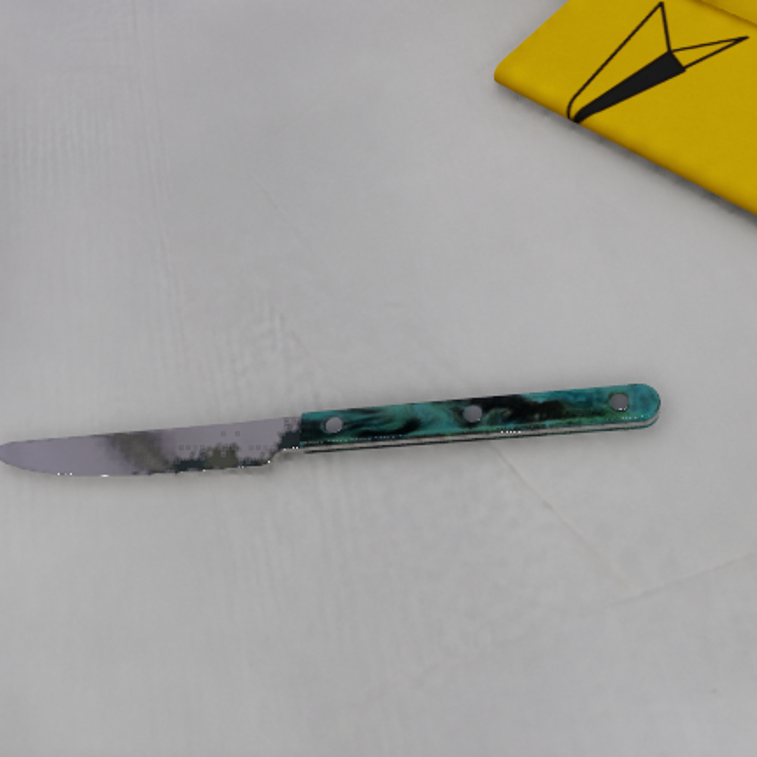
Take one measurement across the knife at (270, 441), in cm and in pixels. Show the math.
Real size ≈ 22.3 cm
Edges: (14, 467), (660, 402)
Size in the image = √((660 - 14)² + (467 - 402)²) = 649 px
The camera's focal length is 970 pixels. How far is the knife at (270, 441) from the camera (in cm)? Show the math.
Depth = focal length · real size / size in the image = 970 · 22.3 / 649 = 33.3 cm
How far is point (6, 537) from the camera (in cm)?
33.7
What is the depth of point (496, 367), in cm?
33.2
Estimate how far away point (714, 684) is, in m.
0.266
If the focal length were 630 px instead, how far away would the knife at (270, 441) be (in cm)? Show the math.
Depth = focal length · real size / size in the image = 630 · 22.3 / 649 = 21.6 cm
